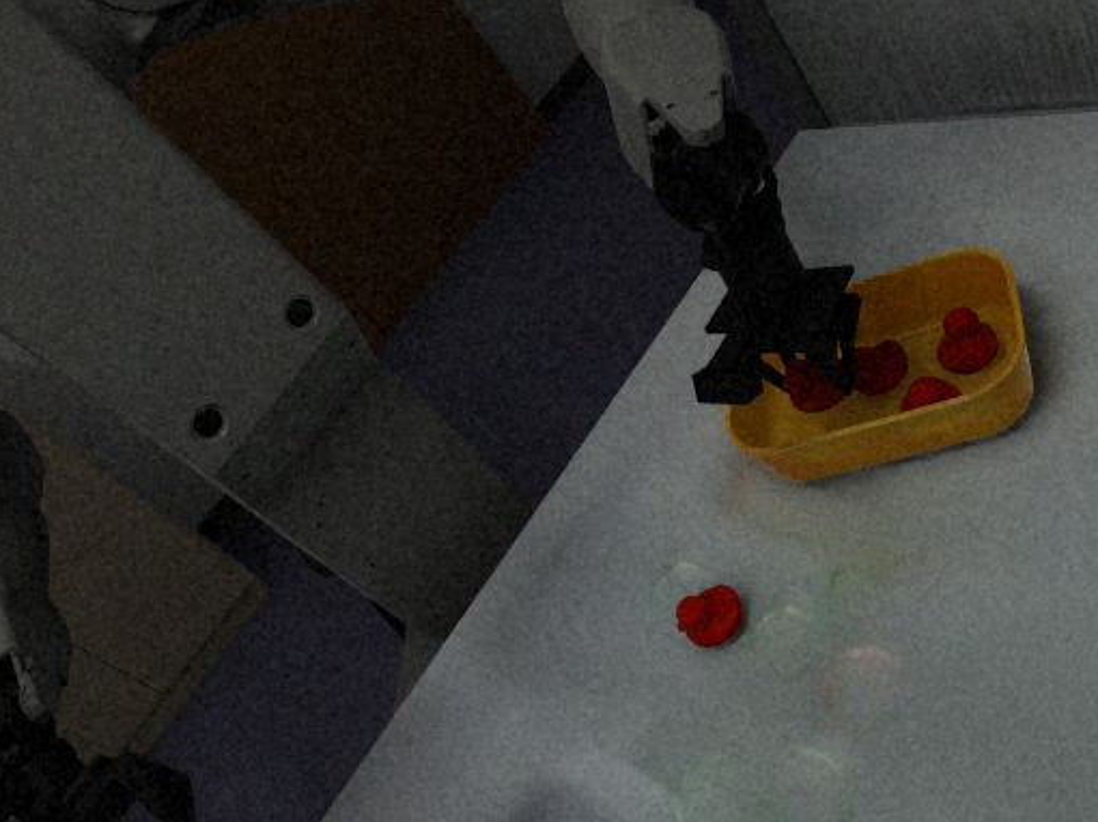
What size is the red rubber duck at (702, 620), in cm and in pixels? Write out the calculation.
Real size ≈ 5.3 cm
Opposite edges: (680, 630), (742, 605)
Apparent size = √((742 − 680)² + (630 − 605)²) = 67 px
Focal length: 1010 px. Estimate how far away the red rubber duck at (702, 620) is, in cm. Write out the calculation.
Distance from the camera = focal length × real size / apparent size = 1010 × 5.3 / 67 = 79.9 cm
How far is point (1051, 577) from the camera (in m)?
0.674
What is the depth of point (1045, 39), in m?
0.970
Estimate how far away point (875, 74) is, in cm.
113.6
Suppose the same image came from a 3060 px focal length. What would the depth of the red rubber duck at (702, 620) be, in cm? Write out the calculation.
Distance from the camera = focal length × real size / apparent size = 3060 × 5.3 / 67 = 242.1 cm
